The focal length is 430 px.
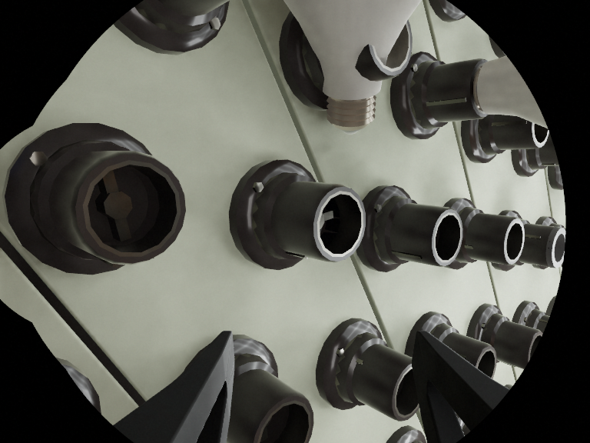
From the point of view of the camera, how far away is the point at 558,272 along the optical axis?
1.755 ft

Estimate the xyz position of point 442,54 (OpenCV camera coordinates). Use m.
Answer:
(0.112, -0.125, 0.325)

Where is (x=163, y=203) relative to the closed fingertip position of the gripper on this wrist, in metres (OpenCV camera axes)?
(-0.056, -0.045, 0.020)

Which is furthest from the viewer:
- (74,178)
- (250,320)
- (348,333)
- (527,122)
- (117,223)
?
(527,122)

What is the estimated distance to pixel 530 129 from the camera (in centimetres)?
32.4

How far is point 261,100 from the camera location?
224 mm

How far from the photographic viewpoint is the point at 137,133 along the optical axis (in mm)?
185

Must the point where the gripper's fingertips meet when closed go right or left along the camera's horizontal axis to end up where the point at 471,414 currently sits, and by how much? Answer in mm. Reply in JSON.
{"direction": "right", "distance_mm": 29}

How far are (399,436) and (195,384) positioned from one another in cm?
28.9

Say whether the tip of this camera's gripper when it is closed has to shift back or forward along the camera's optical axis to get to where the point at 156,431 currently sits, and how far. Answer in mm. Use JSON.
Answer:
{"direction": "back", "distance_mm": 57}

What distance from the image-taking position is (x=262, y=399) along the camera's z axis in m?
0.189

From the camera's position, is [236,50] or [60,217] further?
[236,50]

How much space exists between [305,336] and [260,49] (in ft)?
0.542

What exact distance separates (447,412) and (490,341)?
307 mm

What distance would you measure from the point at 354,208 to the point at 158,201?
0.307ft

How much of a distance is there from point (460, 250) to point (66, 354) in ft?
0.910

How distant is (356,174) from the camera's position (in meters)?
0.277

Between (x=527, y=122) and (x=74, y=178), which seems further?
(x=527, y=122)

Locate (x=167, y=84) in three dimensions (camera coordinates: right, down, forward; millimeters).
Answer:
(-57, -60, 191)

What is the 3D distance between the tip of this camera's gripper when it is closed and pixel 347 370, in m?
0.141

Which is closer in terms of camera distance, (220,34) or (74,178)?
(74,178)

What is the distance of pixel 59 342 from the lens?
17.4cm

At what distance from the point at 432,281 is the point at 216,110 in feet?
0.756

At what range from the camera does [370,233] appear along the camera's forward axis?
10.87 inches

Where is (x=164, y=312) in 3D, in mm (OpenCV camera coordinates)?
(-61, 43, 202)

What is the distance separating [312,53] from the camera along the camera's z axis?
22.0cm

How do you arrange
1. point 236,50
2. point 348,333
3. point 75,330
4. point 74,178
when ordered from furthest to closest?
point 348,333 > point 236,50 > point 75,330 > point 74,178
